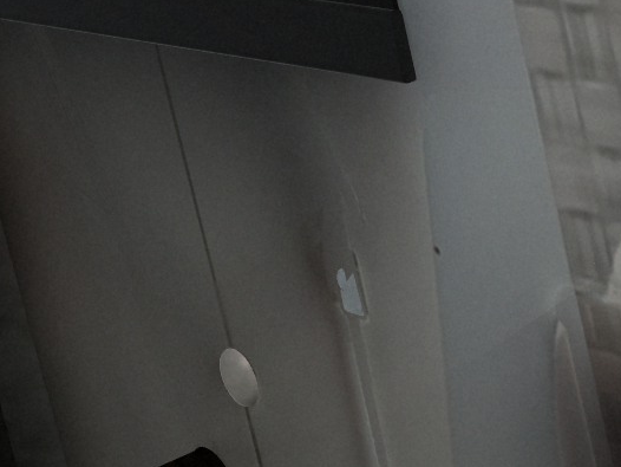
Along the optical axis, the spot at pixel [97, 297] is offset behind the spot at pixel [551, 133] by 0.46 m.
The camera is separated from the spot at pixel [108, 281] by 2.08 m.
The nearer to the camera, of the spot at pixel [250, 422] and the spot at pixel [443, 181], is the spot at pixel [443, 181].
The photo places the spot at pixel [224, 421] at a depth of 2.02 m.
